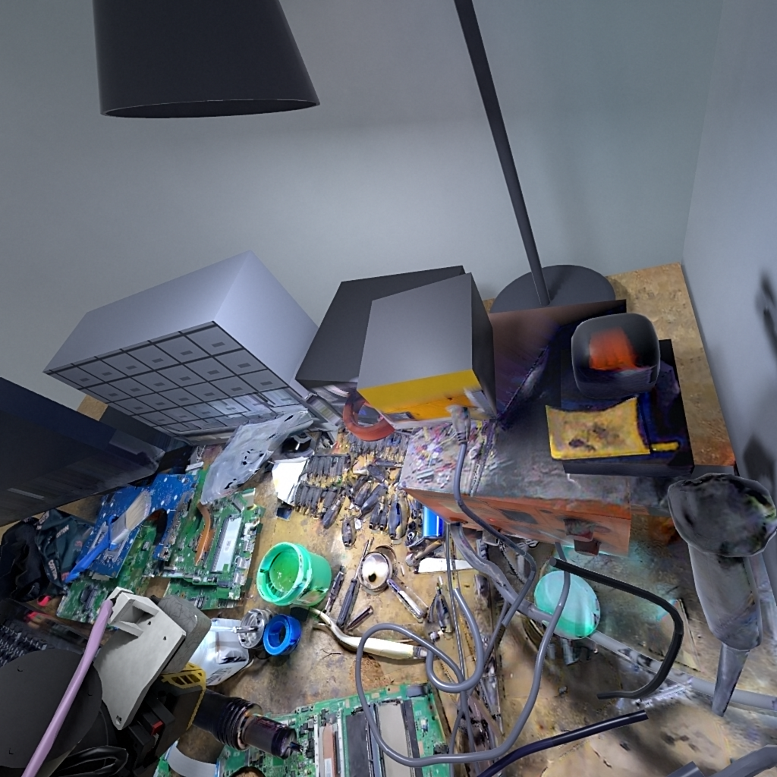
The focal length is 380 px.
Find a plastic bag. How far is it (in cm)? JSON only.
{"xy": [237, 463], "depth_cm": 55.8}
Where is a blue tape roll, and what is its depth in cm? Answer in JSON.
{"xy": [269, 637], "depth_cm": 44.8}
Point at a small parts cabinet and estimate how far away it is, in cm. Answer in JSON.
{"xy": [203, 355], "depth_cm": 45.6}
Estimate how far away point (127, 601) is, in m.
0.28
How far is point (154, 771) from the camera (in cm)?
27.3
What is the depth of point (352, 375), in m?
0.46
